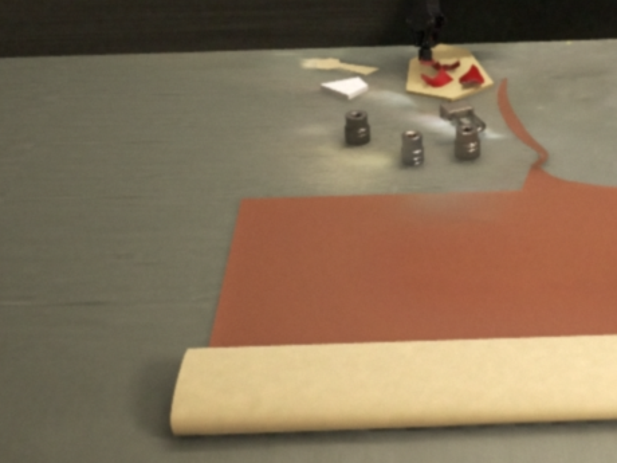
Q: What's the depth to the spot at pixel x=498, y=436? Answer in meters. Tell me briefly.
A: Around 1.47 meters.
Q: Estimate depth: the spot at pixel x=176, y=85. Answer in meters. Tell me briefly.
A: Looks like 2.37 meters.
Q: Find the distance between the spot at pixel x=317, y=164 and the camera. Answer in meters. Tell me briefly.
A: Approximately 2.07 meters.
Q: Looking at this photo, what's the depth of the spot at pixel x=610, y=146? Answer in meters. Tell me briefly.
A: Looks like 2.05 meters.
Q: how far apart the spot at pixel x=109, y=149 and the spot at pixel x=255, y=98
Answer in meters. Tell me briefly.
A: Best guess: 0.28 meters.
